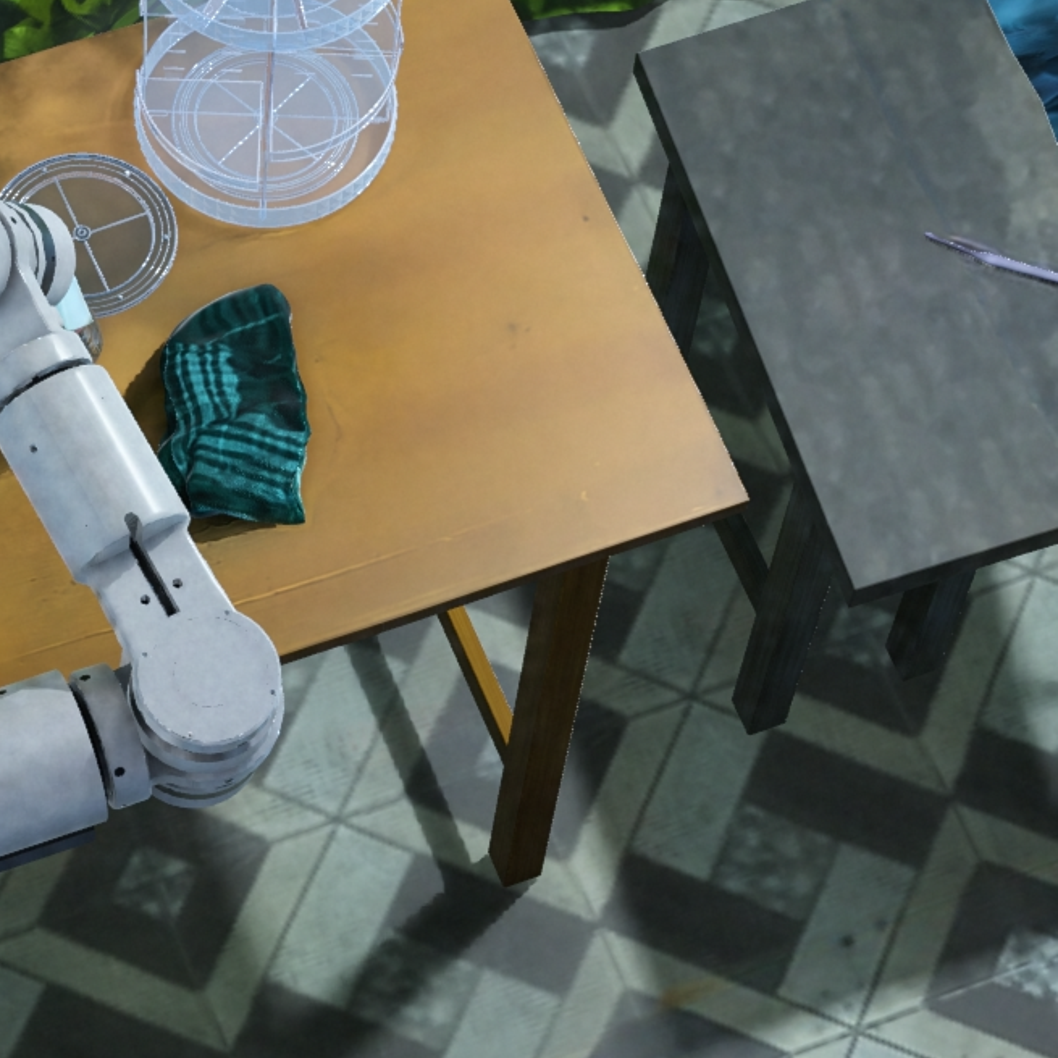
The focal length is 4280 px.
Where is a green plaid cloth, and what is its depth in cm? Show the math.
Position in the image: (241, 433)
Edges: (165, 402), (306, 405)
Apparent size = √((306 − 165)² + (405 − 402)²) = 141 px
Physical size ≈ 12.4 cm
Depth = focal length × physical size ÷ apparent size = 4280 × 12.4 ÷ 141 = 376.4 cm
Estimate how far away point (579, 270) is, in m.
3.73
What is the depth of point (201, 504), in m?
3.57
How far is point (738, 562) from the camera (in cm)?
443.7
